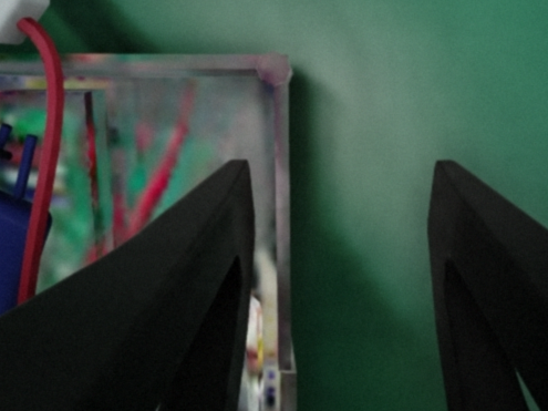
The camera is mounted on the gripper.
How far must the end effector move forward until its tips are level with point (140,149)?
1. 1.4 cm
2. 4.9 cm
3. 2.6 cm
1
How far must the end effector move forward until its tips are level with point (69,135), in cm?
0.7 cm
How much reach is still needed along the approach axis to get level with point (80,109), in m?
0.009 m
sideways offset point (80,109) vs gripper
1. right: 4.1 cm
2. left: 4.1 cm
2
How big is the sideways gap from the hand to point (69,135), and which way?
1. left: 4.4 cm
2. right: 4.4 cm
1
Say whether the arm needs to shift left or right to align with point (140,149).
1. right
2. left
2
